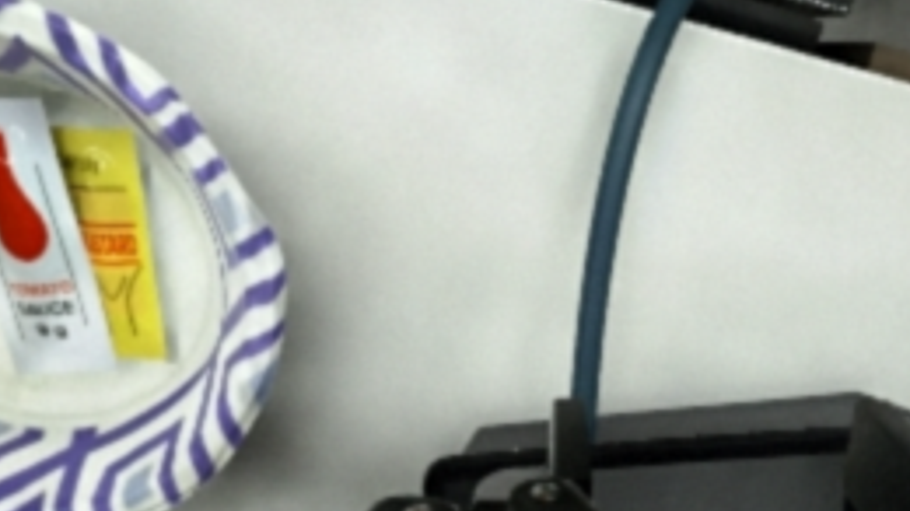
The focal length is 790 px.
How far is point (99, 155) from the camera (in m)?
0.221
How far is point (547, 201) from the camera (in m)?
0.246
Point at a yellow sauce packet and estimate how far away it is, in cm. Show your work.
Location: (127, 278)
Endpoints: (90, 129), (135, 356)
Apparent span = sqrt((135 - 90)**2 + (356 - 129)**2) = 231 px
True span ~ 6.8 cm
Depth = focal length * true span / apparent span = 790 * 6.8 / 231 = 23.3 cm
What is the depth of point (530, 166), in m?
0.241
